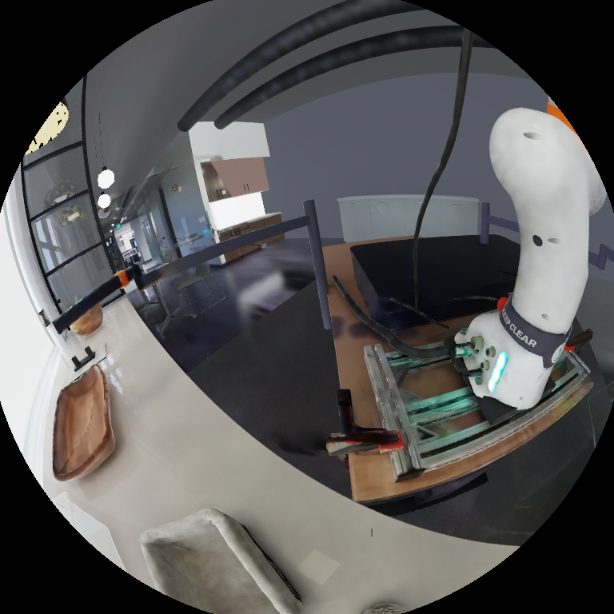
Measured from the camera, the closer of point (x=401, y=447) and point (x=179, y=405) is point (x=401, y=447).
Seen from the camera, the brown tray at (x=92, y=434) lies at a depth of 312 mm.
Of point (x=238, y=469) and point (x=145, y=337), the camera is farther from point (x=145, y=337).
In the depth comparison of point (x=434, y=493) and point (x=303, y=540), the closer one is point (x=303, y=540).
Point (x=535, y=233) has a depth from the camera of 134 mm.
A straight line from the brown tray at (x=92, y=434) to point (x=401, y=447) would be 713 mm long.
